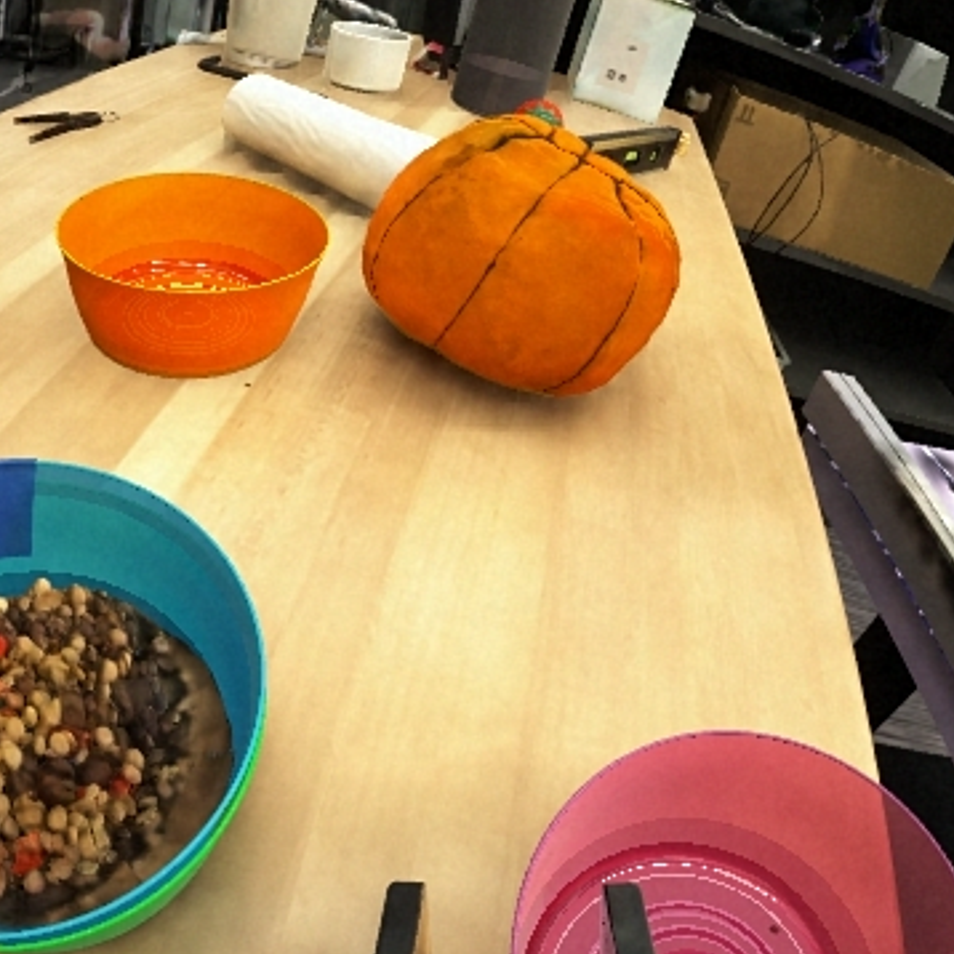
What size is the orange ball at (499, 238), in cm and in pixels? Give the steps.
Physical span ≈ 13.2 cm
Endpoints: (394, 176), (655, 332)
Apparent span = √((655 − 394)² + (332 − 176)²) = 304 px
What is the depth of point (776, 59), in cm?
164.9
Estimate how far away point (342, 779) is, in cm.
19.5
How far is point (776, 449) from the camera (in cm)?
38.5
